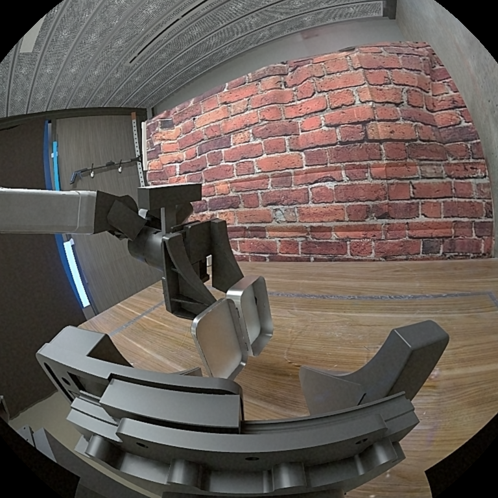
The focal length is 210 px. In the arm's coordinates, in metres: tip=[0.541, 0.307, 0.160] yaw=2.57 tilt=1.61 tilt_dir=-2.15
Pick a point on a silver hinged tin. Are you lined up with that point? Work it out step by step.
Silver hinged tin: pixel (227, 319)
Where the gripper would land if lowered vertically: (275, 452)
Gap right in the picture ≈ -0.023 m
Gap up in the picture ≈ 0.075 m
Picture right, in the arm's axes = (cos(yaw), sin(yaw)) = (cos(2.57), sin(2.57)) = (-0.841, 0.541)
Picture up, in the arm's axes = (-sin(yaw), cos(yaw)) = (-0.541, -0.841)
Move = gap right × picture right + gap up × picture up = -0.023 × (-0.841, 0.541) + 0.075 × (-0.541, -0.841) = (-0.021, -0.076) m
New position = tip + move = (0.541, 0.307) + (-0.021, -0.076) = (0.520, 0.231) m
Length of the move = √((-0.021)² + (-0.076)²) = 0.079 m
Lined up (within 0.02 m)? 0.079 ≥ 0.02, so no
